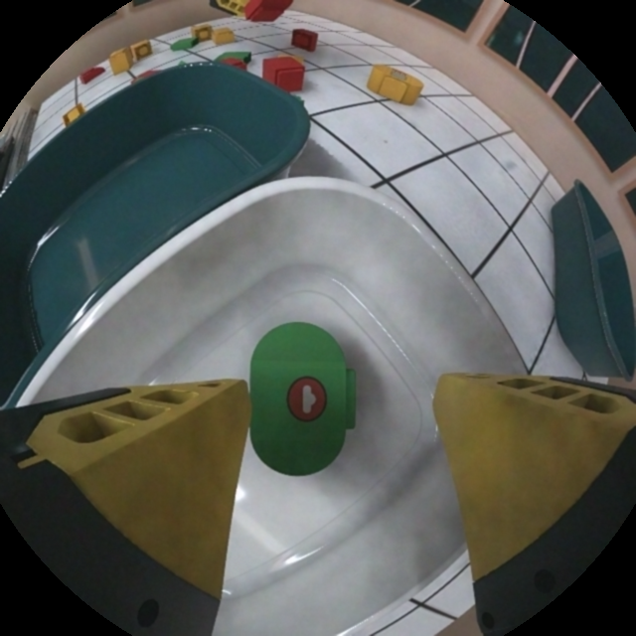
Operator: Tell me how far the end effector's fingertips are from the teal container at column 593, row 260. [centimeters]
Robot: 25.4 centimeters.
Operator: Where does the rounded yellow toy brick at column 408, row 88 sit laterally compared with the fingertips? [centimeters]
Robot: Right: 9.5 centimeters.
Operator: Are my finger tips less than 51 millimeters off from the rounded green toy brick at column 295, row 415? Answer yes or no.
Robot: Yes.
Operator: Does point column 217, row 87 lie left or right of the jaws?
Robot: Left.
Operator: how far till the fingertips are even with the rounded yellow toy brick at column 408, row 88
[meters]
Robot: 0.199 meters.
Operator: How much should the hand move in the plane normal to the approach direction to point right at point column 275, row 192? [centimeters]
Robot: Left: 2.3 centimeters, up: 6.3 centimeters.
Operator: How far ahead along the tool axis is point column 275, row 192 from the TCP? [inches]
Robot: 1.0 inches.
